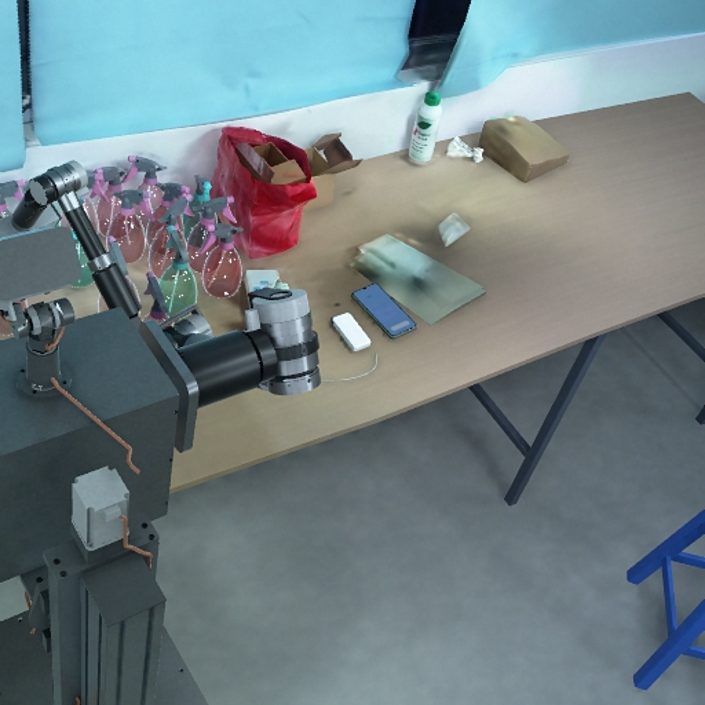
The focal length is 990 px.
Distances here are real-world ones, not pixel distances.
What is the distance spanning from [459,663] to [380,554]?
1.198ft

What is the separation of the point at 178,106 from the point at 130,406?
3.845ft

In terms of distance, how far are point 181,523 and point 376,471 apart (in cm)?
60.8

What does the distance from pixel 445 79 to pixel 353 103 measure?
0.279 m

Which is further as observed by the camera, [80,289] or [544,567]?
[544,567]

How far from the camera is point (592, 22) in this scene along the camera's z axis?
110.26 inches

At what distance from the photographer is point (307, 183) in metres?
2.226

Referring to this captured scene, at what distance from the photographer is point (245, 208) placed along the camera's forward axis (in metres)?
2.245

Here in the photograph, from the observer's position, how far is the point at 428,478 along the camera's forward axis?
296.6 centimetres

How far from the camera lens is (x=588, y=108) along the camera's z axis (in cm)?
302.7

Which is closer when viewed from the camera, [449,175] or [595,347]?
[595,347]

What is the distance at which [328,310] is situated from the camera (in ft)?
7.426

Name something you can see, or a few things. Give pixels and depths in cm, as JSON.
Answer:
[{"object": "brown block", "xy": [497, 141], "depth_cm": 269.4}, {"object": "pink bottle", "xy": [222, 284], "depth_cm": 218.1}, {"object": "phone", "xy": [377, 302], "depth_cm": 228.6}]

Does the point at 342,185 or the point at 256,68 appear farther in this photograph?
the point at 342,185

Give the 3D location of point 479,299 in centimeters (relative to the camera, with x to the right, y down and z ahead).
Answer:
(30.4, -12.6, 235.3)

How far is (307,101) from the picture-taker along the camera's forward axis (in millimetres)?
2403

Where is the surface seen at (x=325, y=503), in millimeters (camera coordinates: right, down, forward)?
(-77, 433, 2830)

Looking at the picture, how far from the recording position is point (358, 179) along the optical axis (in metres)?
2.600
